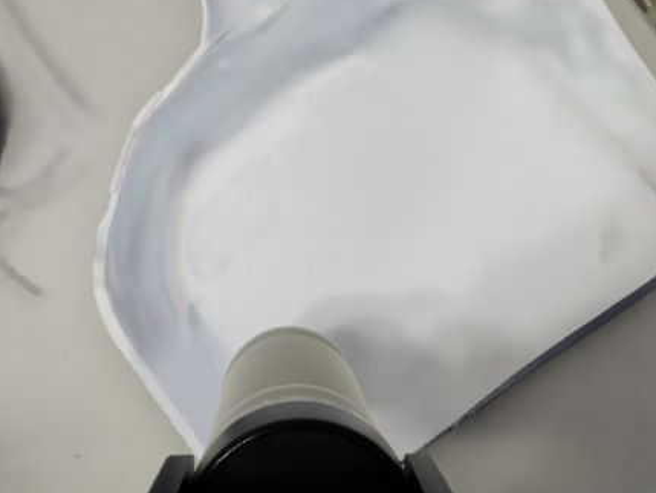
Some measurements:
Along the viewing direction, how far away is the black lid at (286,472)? 0.134m
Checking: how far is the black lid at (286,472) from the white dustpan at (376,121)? 0.198m
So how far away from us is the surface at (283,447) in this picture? 0.134m
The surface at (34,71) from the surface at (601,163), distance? 0.273m
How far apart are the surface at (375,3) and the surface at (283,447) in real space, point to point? 0.207m
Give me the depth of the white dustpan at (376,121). 0.299m
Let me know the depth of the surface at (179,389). 0.270m
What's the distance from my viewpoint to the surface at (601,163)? 0.307m
